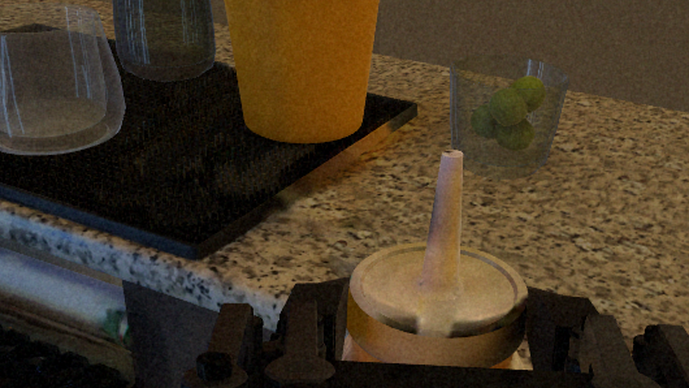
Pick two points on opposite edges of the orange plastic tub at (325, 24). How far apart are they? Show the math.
Real size ~ 10.0 cm
Edges: (232, 48), (372, 48)
Apparent size = 372 - 232 = 140 px
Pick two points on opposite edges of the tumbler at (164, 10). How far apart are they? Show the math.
Real size ~ 8.2 cm
Edges: (113, 14), (211, 8)
Apparent size = sqrt((211 - 113)**2 + (14 - 8)**2) = 98 px
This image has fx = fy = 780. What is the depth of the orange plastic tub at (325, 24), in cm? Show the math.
Depth = focal length * real size / apparent size = 780 * 10.0 / 140 = 55.7 cm
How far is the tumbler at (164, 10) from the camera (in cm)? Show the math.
Depth = focal length * real size / apparent size = 780 * 8.2 / 98 = 65.3 cm
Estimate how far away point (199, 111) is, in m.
0.63
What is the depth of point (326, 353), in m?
0.18
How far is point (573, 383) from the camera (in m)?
0.14
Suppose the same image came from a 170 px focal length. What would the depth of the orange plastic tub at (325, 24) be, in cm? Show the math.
Depth = focal length * real size / apparent size = 170 * 10.0 / 140 = 12.1 cm
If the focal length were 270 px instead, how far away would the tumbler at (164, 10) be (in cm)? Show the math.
Depth = focal length * real size / apparent size = 270 * 8.2 / 98 = 22.6 cm
